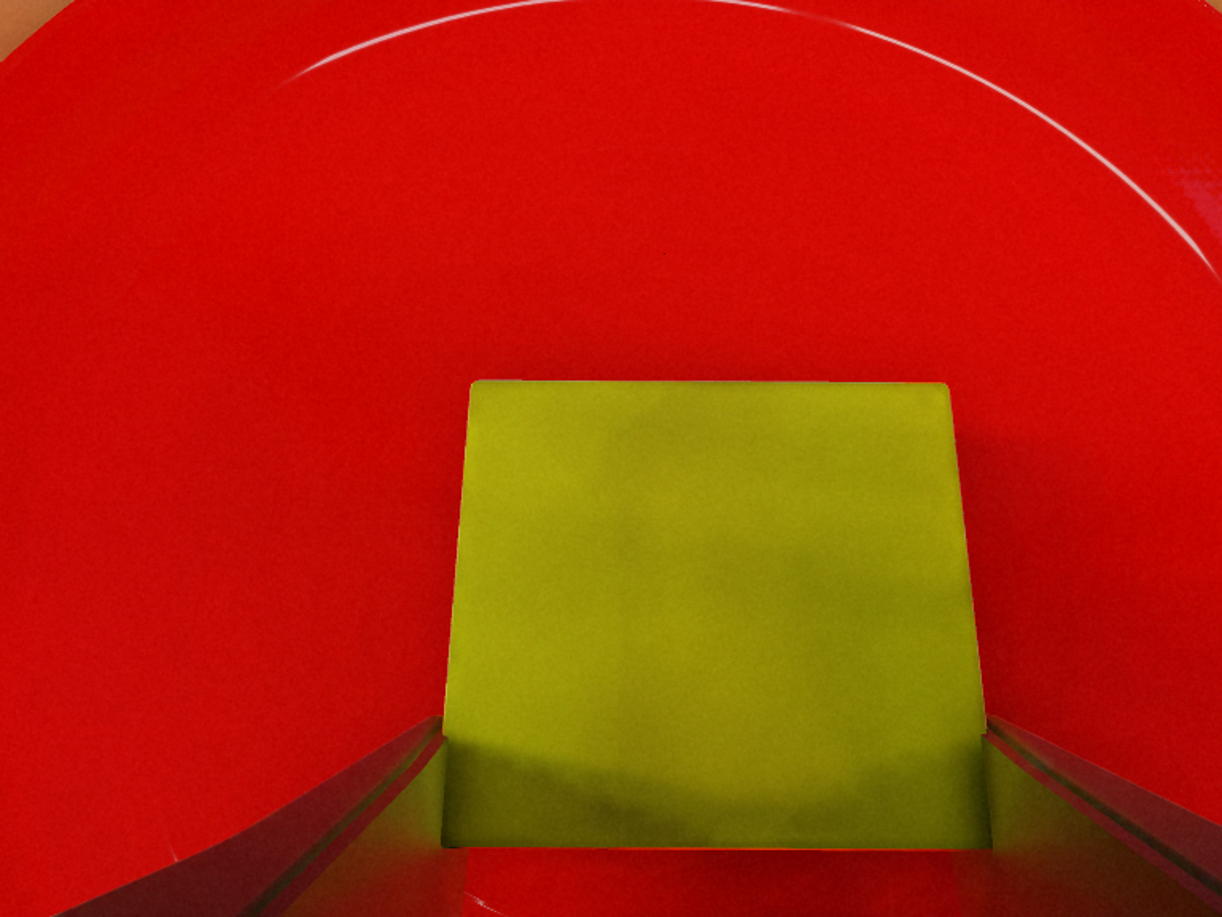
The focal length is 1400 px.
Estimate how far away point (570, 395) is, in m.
0.117
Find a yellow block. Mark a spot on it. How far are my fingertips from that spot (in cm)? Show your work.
Where the fingertips would meet: pixel (695, 755), depth: about 11.3 cm
Yellow block: pixel (654, 564), depth: about 10.9 cm
Ahead = object depth - fingertip depth = 10.9 - 11.3 = -0.4 cm
Right of the fingertips: about -0.3 cm
Down from the fingertips: about -1.6 cm
Total distance = sqrt(ahead^2 + right^2 + down^2) = sqrt((-0.4)^2 + (-0.3)^2 + (-1.6)^2) = 1.7 cm
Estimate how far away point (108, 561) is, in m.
0.160
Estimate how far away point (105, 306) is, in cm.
16.9
